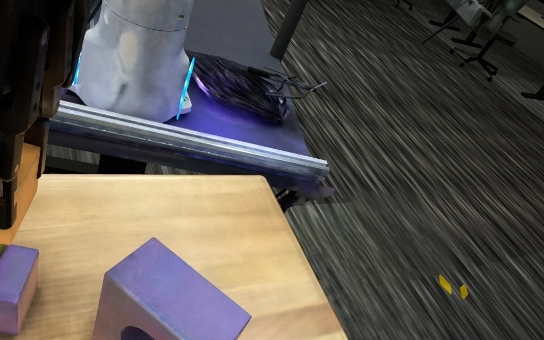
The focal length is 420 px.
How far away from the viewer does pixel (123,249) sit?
~13 inches
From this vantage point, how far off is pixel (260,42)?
~40 inches
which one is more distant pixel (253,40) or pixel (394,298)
pixel (394,298)
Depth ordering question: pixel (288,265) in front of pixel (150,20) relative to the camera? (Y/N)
Y
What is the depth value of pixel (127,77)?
~22 inches
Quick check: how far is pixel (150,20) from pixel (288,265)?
~13 inches
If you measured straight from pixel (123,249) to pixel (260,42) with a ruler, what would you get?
~31 inches
